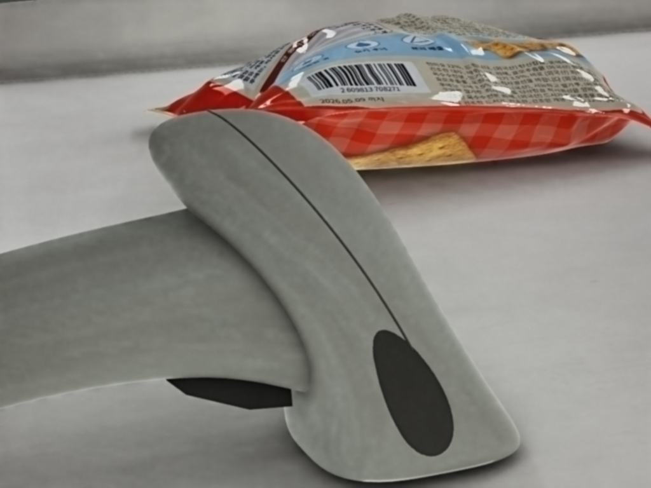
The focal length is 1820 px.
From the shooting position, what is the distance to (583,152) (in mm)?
722

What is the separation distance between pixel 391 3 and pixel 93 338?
2.188 ft

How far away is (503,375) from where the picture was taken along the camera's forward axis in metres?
0.47

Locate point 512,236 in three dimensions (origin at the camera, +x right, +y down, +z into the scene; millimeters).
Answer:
(62, -2, 603)

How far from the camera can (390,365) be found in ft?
1.25

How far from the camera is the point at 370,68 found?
2.290 ft

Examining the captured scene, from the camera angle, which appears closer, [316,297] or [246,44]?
[316,297]

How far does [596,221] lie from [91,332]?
0.27 m

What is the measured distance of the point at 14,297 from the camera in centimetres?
37.6

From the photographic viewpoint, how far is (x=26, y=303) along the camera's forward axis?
0.38m

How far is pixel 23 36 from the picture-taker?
3.333 ft

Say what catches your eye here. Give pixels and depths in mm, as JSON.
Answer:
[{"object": "grey barcode scanner", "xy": [273, 253], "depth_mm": 378}]

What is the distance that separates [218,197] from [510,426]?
0.280 feet

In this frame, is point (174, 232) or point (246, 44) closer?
point (174, 232)

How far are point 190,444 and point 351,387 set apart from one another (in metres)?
0.07

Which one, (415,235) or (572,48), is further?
(572,48)

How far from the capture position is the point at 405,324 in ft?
1.25

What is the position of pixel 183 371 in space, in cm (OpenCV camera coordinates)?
(-3.1, 2.8, 39.4)
